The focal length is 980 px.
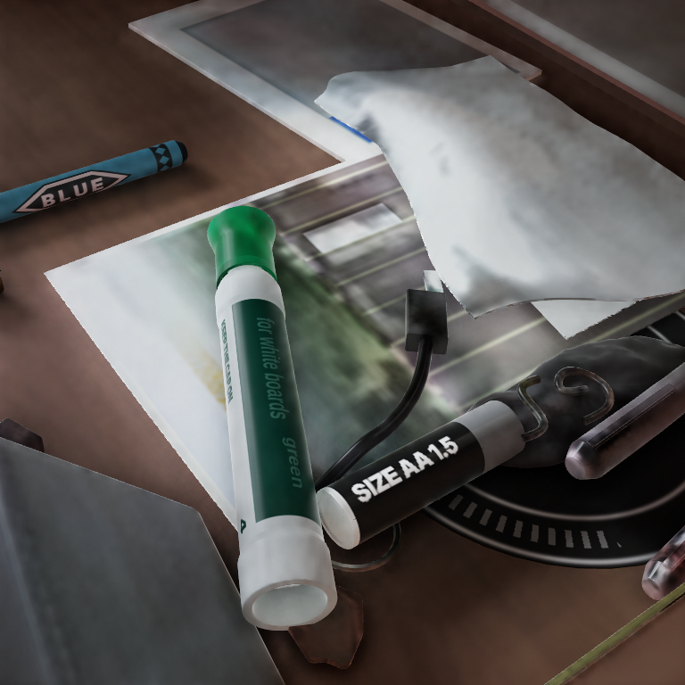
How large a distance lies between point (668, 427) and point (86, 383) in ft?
0.47

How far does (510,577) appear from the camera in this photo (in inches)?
8.16

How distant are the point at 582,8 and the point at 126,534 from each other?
122mm

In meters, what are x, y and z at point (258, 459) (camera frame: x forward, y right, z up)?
(0.201, -0.017, -0.024)

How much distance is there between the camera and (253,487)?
197mm

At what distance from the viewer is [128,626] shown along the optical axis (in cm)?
15.5

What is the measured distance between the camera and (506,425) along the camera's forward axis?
0.720ft

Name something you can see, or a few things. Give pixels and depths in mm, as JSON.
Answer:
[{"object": "green dry erase marker", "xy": [262, 474], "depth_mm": 198}, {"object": "pen", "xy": [599, 457], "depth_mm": 215}, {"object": "black battery", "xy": [421, 460], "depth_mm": 209}, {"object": "white paper", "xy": [500, 195], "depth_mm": 261}]

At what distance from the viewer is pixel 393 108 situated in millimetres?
299

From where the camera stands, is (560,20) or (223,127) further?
(223,127)

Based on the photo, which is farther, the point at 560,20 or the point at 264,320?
the point at 264,320

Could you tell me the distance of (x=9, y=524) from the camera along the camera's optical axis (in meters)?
0.15

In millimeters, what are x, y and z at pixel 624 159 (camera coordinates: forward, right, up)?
(297, 85, 55)

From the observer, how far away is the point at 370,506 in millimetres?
201

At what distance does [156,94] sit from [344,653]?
218mm

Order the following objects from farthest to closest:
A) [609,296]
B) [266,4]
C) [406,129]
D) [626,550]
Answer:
[266,4], [406,129], [609,296], [626,550]

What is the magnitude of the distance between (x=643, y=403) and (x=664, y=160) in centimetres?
13.5

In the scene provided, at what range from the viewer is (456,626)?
0.20 m
